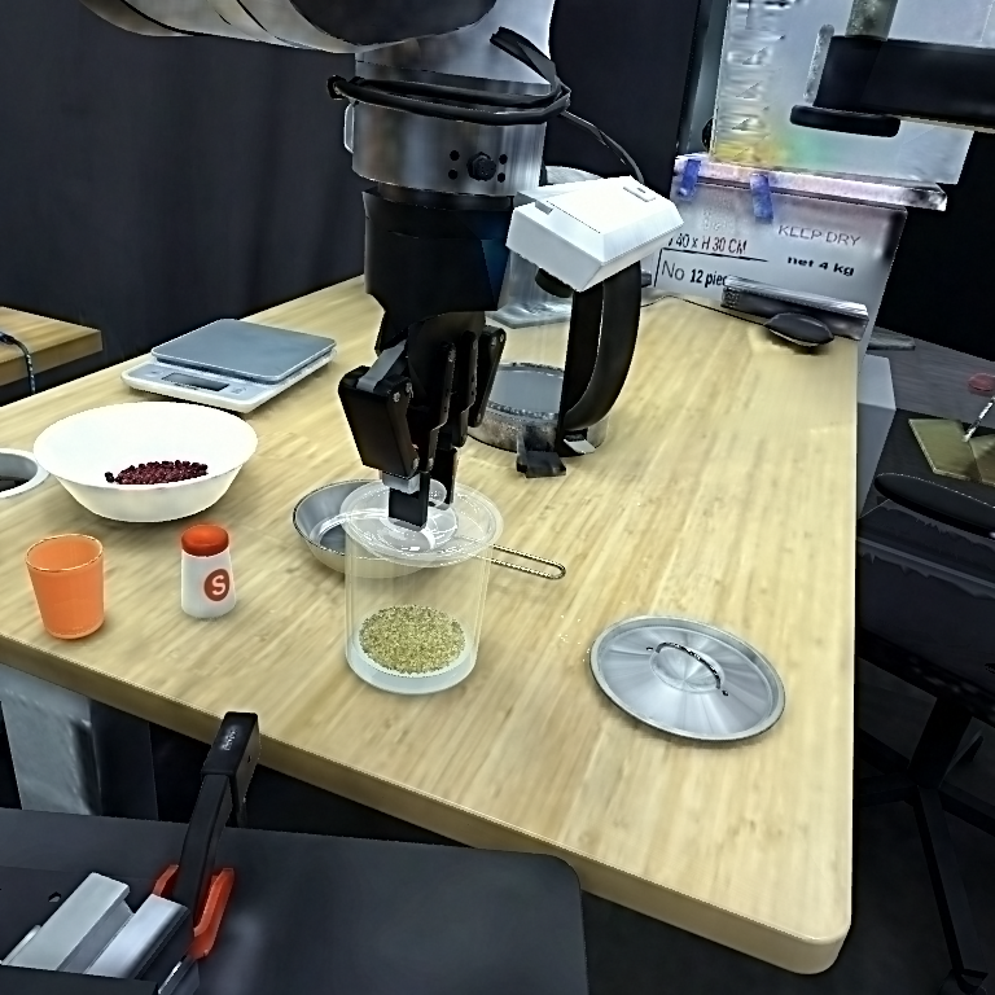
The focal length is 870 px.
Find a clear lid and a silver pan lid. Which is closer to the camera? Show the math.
Clear lid: at (448, 535), depth ≈ 47.3 cm
Silver pan lid: at (733, 689), depth ≈ 53.3 cm
Depths: 47.3 < 53.3
Closer to the camera: clear lid
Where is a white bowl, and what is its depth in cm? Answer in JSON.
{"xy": [196, 435], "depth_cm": 72.3}
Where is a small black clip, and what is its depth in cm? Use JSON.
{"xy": [529, 467], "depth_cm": 77.6}
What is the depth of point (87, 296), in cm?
210.5
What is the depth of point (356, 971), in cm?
35.5
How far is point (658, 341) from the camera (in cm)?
122.2
